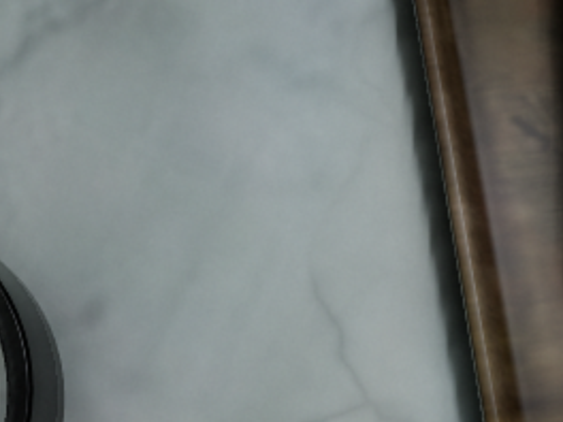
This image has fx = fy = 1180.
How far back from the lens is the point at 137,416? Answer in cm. The camera sees the point at 137,416 at a depth of 32.7 cm.
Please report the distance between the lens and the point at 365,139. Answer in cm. In this image, the depth of the point at 365,139 is roughly 34.5 cm.
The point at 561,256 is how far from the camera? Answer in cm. The range from the camera to the point at 561,256 is 32.6 cm.
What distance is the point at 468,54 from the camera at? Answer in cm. The point at 468,54 lies at roughly 33.9 cm from the camera.
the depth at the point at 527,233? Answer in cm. Judging by eye, the point at 527,233 is 32.8 cm from the camera.
